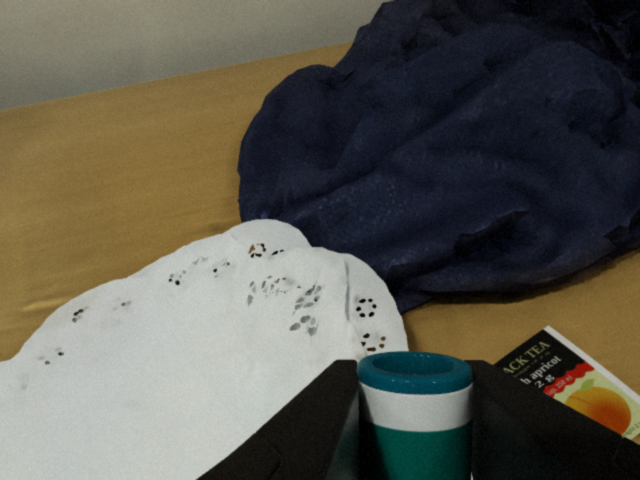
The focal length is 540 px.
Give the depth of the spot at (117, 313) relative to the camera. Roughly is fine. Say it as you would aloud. thirty-four centimetres
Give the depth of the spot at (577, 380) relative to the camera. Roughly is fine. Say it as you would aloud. twenty-six centimetres
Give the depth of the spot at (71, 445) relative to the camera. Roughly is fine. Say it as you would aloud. twenty-seven centimetres
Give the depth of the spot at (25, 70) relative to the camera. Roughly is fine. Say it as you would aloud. sixty-seven centimetres
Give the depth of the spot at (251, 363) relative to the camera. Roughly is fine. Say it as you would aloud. twenty-nine centimetres
